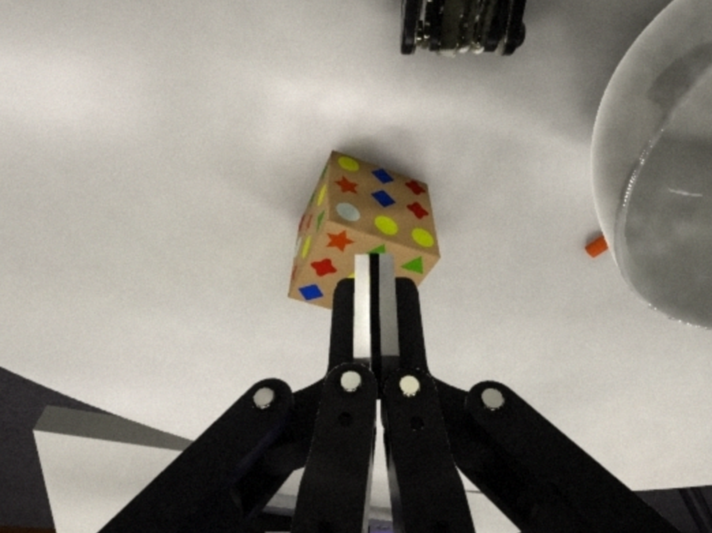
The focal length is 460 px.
How distant is the surface at [670, 265] from the gripper fingertips? Measure in meters. Format: JSON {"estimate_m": 0.139}
